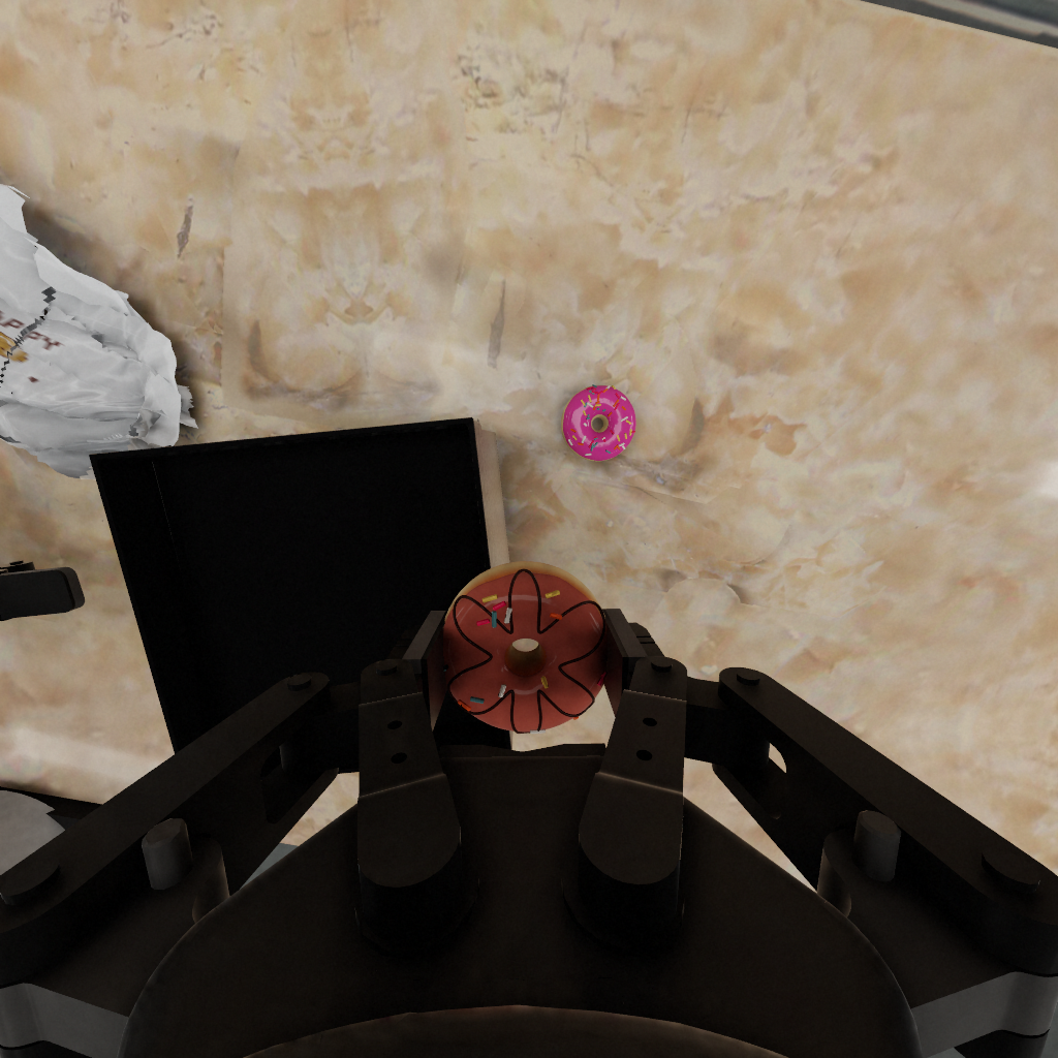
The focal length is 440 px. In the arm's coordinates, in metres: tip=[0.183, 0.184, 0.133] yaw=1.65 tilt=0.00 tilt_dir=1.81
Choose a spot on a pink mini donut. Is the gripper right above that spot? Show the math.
Pink mini donut: pixel (593, 400)
Going straight down, the gripper lands at: (525, 523)
Gap right in the picture ≈ 0.050 m
Gap up in the picture ≈ 0.093 m
Picture right, in the arm's axes = (cos(yaw), sin(yaw)) = (cos(1.65), sin(1.65)) = (-0.079, 0.997)
Picture up, in the arm's axes = (-sin(yaw), cos(yaw)) = (-0.997, -0.079)
Move = gap right × picture right + gap up × picture up = 0.050 × (-0.079, 0.997) + 0.093 × (-0.997, -0.079) = (-0.097, 0.043) m
New position = tip + move = (0.183, 0.184) + (-0.097, 0.043) = (0.086, 0.227) m
Distance to move = √((-0.097)² + 0.043²) = 0.106 m
Lined up (within 0.02 m)? 0.106 ≥ 0.02, so no
